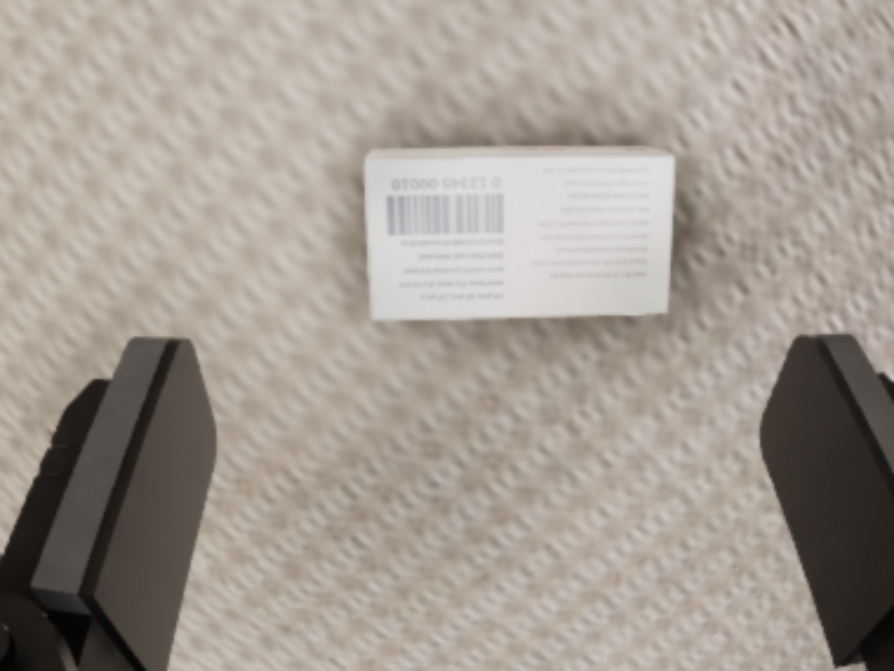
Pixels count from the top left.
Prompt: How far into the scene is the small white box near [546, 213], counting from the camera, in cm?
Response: Looks like 13.1 cm.

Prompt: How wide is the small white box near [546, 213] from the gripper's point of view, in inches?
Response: Roughly 1.2 in.

